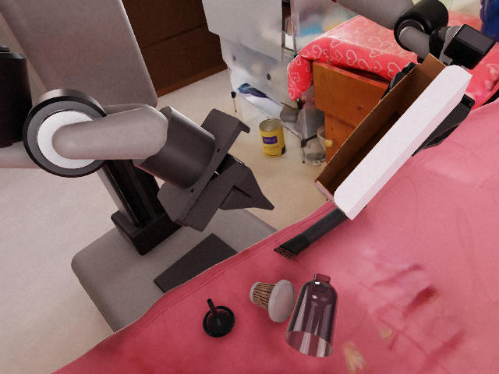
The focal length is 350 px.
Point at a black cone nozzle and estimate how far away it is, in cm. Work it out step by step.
Position in the image: (217, 319)
Endpoints: (215, 337), (221, 306)
Size in the image = √((221 − 215)² + (337 − 306)²) = 32 px
Real size ≈ 4.1 cm
Distance = focal length × real size / size in the image = 350 × 4.1 / 32 = 44.8 cm
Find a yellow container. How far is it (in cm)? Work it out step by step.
Position in the image: (272, 145)
Endpoints: (269, 118), (275, 158)
Size in the image = √((275 − 269)² + (158 − 118)²) = 40 px
Real size ≈ 16.8 cm
Distance = focal length × real size / size in the image = 350 × 16.8 / 40 = 147.0 cm
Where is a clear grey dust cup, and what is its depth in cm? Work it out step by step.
Position in the image: (306, 314)
Endpoints: (307, 355), (317, 273)
Size in the image = √((317 − 307)² + (355 − 273)²) = 83 px
Real size ≈ 9.5 cm
Distance = focal length × real size / size in the image = 350 × 9.5 / 83 = 40.1 cm
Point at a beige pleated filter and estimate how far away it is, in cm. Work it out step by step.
Position in the image: (278, 302)
Endpoints: (260, 282), (291, 310)
Size in the image = √((291 − 260)² + (310 − 282)²) = 42 px
Real size ≈ 5.2 cm
Distance = focal length × real size / size in the image = 350 × 5.2 / 42 = 43.3 cm
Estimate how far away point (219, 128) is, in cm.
31.1
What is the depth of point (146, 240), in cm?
94.8
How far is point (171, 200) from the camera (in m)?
0.317
